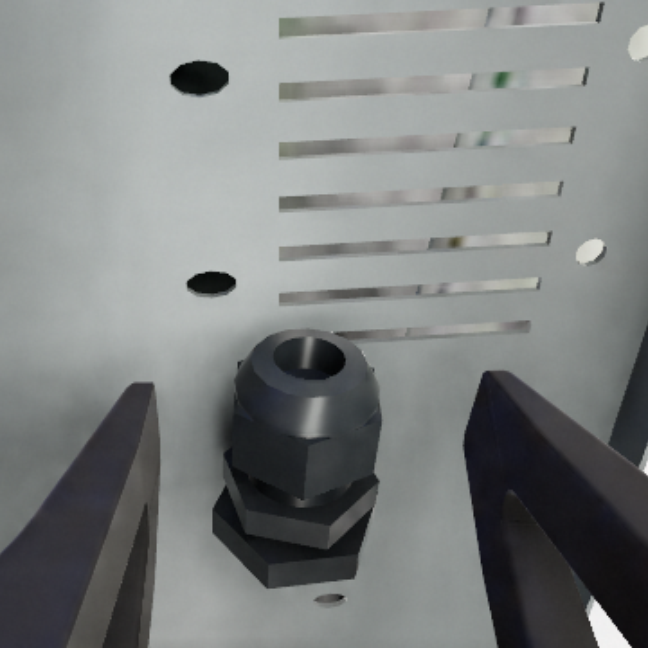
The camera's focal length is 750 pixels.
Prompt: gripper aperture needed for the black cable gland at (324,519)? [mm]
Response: Somewhere near 19 mm.

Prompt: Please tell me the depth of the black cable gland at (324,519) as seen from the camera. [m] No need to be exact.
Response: It's roughly 0.09 m from the lens.

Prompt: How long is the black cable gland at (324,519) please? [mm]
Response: It comes to about 34 mm.

